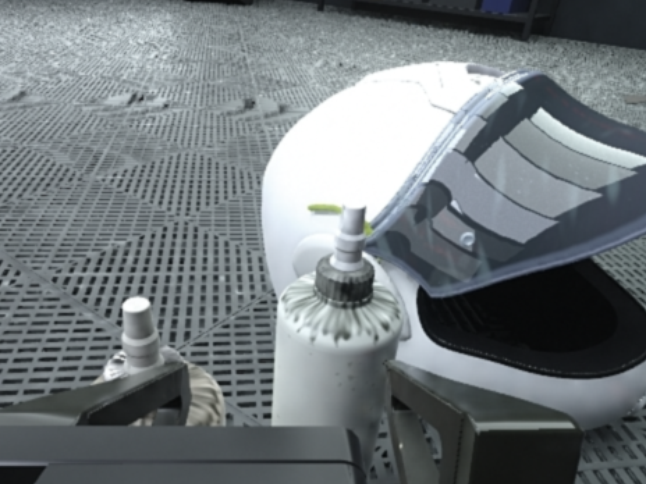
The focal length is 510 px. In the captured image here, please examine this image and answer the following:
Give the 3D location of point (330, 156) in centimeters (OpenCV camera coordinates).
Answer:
(0.5, -6.2, 38.2)

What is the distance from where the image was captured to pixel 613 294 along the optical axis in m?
0.441

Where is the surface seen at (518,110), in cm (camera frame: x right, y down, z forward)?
(12.4, -8.3, 34.0)

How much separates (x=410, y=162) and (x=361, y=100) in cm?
8.1

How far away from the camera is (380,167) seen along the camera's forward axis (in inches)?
14.01

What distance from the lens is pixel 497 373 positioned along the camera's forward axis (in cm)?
34.1

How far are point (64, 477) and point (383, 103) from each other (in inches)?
13.88

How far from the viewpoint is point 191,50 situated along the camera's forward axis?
1.817 metres

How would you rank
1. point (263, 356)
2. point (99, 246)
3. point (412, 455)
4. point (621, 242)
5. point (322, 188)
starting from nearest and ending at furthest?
point (412, 455), point (621, 242), point (322, 188), point (263, 356), point (99, 246)

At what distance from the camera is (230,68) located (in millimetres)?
1583

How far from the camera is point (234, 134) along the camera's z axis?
40.39 inches

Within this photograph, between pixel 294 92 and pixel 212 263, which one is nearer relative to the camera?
pixel 212 263

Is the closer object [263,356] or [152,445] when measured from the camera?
[152,445]

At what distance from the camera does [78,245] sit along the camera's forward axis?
0.603 metres

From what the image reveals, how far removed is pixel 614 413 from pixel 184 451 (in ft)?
1.245

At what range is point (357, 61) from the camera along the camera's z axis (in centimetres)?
186.5

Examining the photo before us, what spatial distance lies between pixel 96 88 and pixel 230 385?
1077 mm

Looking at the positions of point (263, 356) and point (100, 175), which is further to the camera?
point (100, 175)

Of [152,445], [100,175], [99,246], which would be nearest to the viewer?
[152,445]

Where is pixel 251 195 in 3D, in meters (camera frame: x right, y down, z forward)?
(-0.108, -0.068, 0.770)

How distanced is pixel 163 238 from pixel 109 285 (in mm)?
126

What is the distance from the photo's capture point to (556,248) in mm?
299

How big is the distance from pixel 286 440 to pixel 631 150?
1.060 ft
